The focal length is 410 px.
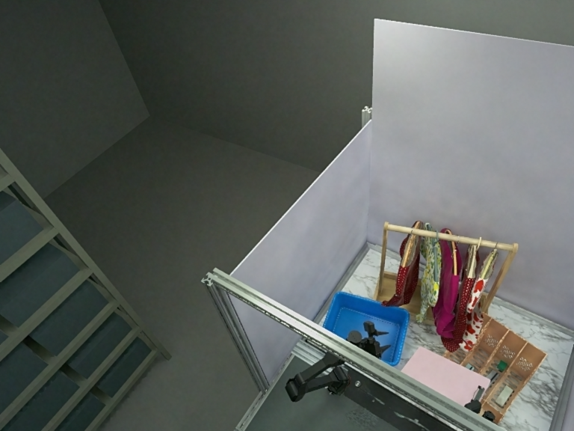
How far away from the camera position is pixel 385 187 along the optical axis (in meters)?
2.11

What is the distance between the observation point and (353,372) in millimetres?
2045

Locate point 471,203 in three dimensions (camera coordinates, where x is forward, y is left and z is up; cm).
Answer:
(186.0, -83.3, 5.2)

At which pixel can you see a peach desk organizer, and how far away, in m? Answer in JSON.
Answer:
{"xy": [513, 338], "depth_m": 1.822}

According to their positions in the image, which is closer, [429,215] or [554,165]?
[554,165]

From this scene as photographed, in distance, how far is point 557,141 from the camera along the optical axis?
1.45 m

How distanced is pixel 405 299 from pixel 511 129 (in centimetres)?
101.9

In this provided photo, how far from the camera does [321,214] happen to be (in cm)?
179.6

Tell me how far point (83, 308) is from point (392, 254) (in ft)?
5.85

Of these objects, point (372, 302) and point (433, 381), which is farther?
point (372, 302)

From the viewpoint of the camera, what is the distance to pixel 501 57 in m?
1.37

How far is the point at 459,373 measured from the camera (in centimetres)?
172.4

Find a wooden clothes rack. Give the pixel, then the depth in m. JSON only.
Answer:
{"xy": [384, 280], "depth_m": 2.360}

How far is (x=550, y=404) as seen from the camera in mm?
1843

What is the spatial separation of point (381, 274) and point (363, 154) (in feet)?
2.13

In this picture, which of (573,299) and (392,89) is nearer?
(392,89)

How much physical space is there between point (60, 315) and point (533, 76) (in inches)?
91.98

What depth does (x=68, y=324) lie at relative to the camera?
7.211 ft

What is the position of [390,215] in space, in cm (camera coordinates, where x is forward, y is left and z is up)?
(224.7, -56.3, -0.2)
